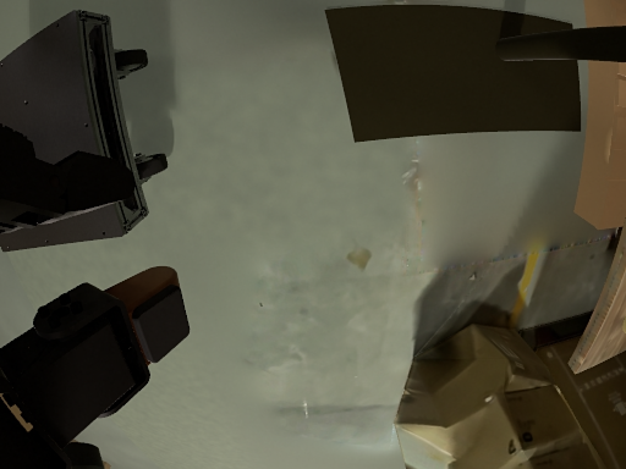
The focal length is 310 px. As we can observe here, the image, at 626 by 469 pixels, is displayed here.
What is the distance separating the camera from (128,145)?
2.144 feet

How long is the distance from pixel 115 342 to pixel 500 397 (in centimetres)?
111.7

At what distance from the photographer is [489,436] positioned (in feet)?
2.496

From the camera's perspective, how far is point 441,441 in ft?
3.298

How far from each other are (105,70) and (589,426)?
6.442 ft

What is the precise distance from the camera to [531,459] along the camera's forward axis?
1.861 ft

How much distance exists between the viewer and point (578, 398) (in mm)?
842

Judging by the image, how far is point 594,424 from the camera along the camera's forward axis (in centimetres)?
71.1

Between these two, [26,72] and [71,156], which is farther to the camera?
[26,72]

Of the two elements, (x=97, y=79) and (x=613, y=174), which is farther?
(x=613, y=174)

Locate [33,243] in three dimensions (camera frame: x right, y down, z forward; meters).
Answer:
(-0.808, 0.027, 0.644)

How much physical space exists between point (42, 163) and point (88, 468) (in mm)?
470

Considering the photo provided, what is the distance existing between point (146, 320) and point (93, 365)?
2.3 cm

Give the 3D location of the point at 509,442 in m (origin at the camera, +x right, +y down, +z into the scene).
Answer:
(0.599, 0.636, 0.666)

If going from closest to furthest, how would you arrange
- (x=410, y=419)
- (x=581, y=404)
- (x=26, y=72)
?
1. (x=26, y=72)
2. (x=581, y=404)
3. (x=410, y=419)

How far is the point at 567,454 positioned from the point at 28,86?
1.761 meters

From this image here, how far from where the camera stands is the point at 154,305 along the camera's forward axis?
0.286ft

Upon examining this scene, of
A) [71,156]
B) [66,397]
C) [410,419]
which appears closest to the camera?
[66,397]

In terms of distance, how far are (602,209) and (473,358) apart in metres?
0.765

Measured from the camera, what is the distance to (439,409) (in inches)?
42.45

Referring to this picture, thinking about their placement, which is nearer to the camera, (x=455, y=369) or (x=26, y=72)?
(x=26, y=72)

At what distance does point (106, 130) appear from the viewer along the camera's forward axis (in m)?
0.632

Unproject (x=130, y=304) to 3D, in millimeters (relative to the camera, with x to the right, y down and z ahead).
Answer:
(-56, 22, 82)
